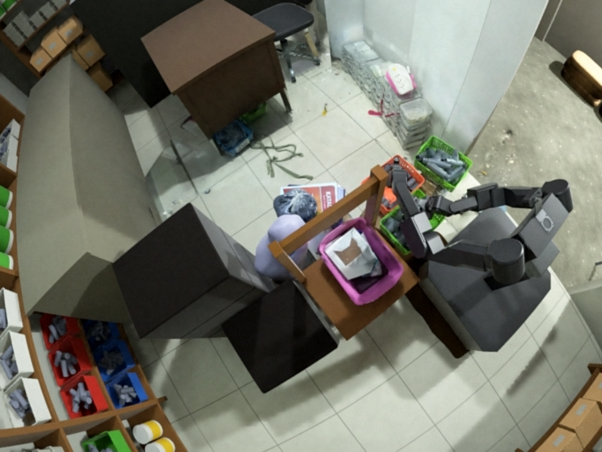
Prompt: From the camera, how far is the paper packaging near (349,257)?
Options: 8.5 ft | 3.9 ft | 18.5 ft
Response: 3.9 ft

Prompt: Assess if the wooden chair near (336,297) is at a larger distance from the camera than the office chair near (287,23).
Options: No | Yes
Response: No

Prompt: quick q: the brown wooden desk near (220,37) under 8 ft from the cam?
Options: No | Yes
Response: Yes

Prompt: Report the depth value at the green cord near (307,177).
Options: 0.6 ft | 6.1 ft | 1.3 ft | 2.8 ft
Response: 6.1 ft

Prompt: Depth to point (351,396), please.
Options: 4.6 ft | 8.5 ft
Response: 4.6 ft

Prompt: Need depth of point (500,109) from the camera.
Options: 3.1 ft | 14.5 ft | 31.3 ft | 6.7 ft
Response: 6.7 ft

